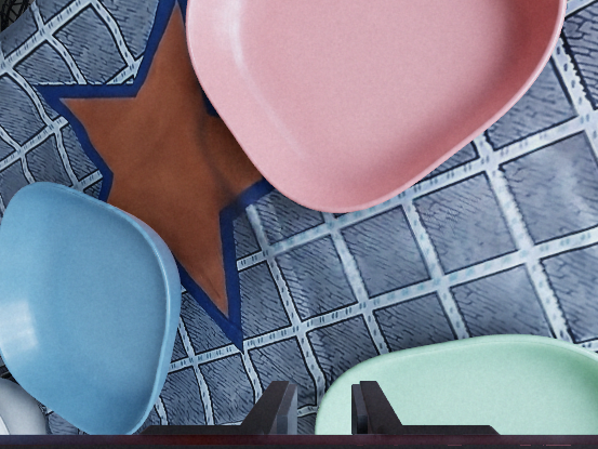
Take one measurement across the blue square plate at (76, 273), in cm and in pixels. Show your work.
Physical span ≈ 14.1 cm
Edges: (60, 416), (103, 201)
Span in the image = √((103 − 60)² + (416 − 201)²) = 219 px
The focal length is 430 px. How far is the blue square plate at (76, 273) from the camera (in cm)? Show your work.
Depth = focal length × physical span ÷ span in the image = 430 × 14.1 ÷ 219 = 27.7 cm
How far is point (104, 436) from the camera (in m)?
0.084
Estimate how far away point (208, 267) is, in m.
0.250
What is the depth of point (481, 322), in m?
0.198
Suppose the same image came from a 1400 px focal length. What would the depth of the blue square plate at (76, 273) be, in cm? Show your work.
Depth = focal length × physical span ÷ span in the image = 1400 × 14.1 ÷ 219 = 90.1 cm
